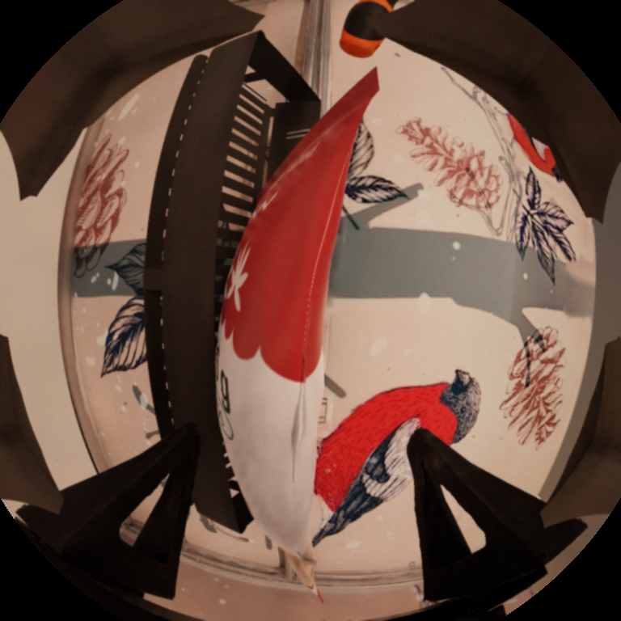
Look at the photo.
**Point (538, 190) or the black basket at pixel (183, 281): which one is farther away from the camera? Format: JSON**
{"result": "point (538, 190)"}

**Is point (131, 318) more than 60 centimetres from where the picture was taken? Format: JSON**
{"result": false}

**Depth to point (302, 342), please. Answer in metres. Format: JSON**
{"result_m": 0.060}

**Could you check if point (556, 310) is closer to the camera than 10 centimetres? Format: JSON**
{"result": false}

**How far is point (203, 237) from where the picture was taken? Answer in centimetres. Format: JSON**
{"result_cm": 11.2}

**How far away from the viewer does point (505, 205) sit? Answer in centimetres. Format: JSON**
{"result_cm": 25.2}

